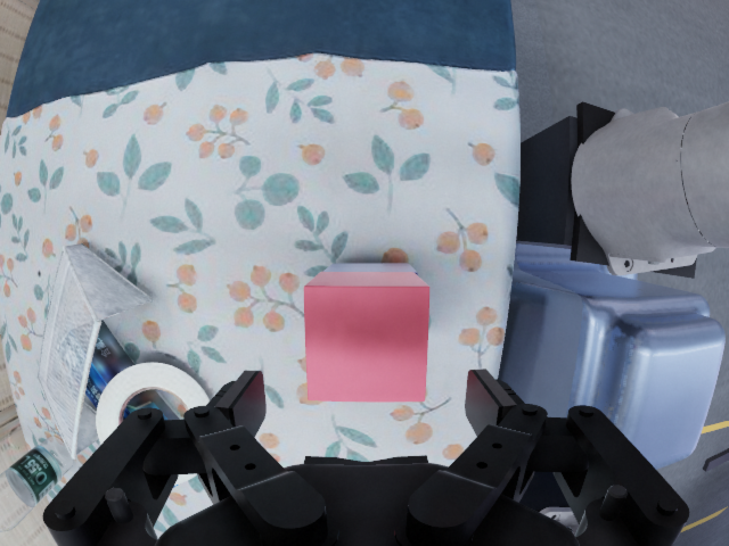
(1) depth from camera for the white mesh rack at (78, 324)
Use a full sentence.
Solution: From where the picture was taken, the white mesh rack at (78, 324) is about 27 cm away.
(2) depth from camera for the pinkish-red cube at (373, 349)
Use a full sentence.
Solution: From where the picture was taken, the pinkish-red cube at (373, 349) is about 20 cm away.
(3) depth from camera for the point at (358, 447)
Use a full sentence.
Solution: From where the picture was taken, the point at (358, 447) is about 36 cm away.
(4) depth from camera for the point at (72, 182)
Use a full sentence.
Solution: From where the picture was taken, the point at (72, 182) is about 33 cm away.
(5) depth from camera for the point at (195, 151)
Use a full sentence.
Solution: From where the picture was taken, the point at (195, 151) is about 33 cm away.
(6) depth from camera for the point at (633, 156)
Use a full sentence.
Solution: From where the picture was taken, the point at (633, 156) is about 23 cm away.
